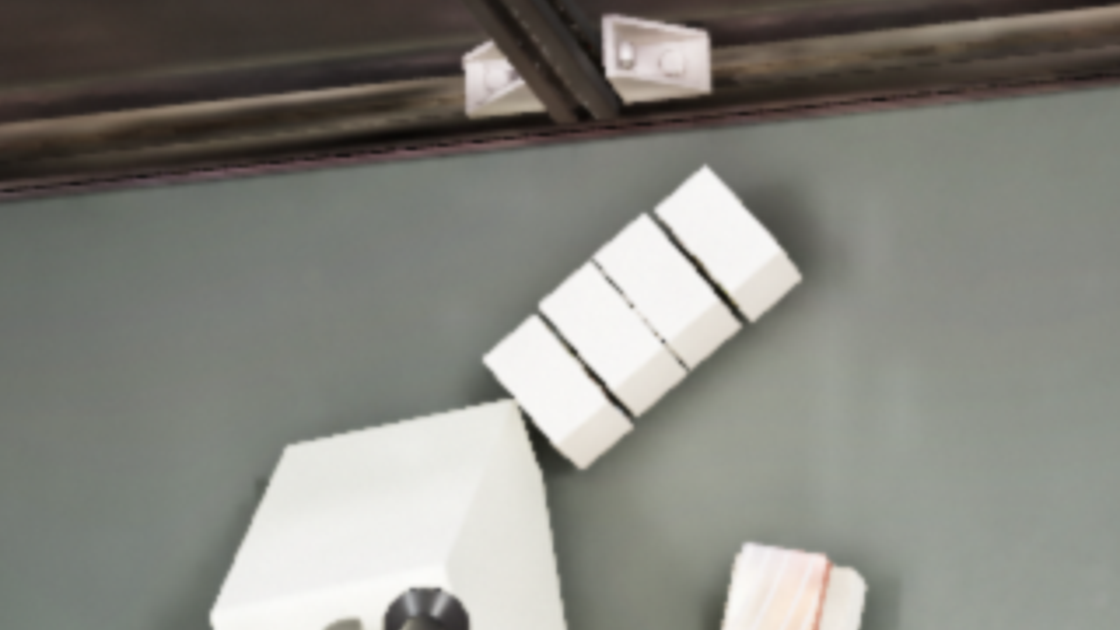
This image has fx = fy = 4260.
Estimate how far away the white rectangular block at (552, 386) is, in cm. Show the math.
True size: about 4.7 cm
Edges: (510, 336), (605, 448)
Size in pixels = sqrt((605 - 510)^2 + (448 - 336)^2) = 147 px
Depth = focal length * true size / size in pixels = 4260 * 4.7 / 147 = 136.2 cm
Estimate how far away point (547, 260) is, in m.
1.344
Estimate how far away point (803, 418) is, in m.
1.322
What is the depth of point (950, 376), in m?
1.320
